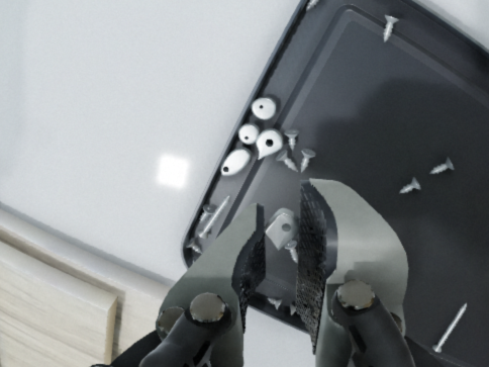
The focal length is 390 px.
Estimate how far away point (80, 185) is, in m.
0.197
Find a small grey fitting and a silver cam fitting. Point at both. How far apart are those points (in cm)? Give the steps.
Small grey fitting: pixel (276, 221), depth ~ 12.9 cm
Silver cam fitting: pixel (232, 160), depth ~ 17.4 cm
Difference in the image plane ~ 3.2 cm
Depth difference = 17.4 - 12.9 = 4.5 cm
Distance = sqrt(difference in the image plane**2 + depth difference**2) = sqrt(3.2**2 + 4.5**2) = 5.5 cm
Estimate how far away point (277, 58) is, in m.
0.160
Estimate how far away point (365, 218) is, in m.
0.089
